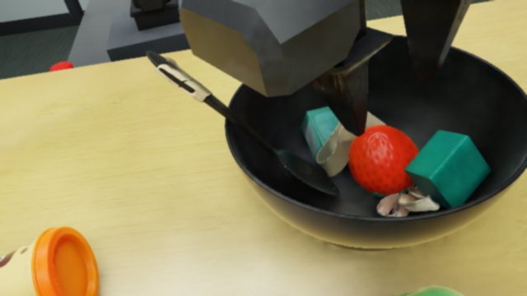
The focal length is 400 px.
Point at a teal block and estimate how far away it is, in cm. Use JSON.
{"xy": [461, 165], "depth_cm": 22.2}
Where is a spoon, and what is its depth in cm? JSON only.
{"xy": [315, 176], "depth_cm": 26.9}
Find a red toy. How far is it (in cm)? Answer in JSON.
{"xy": [387, 162], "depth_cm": 23.6}
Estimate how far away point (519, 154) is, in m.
0.208
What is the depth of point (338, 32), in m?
0.128
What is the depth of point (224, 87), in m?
0.394
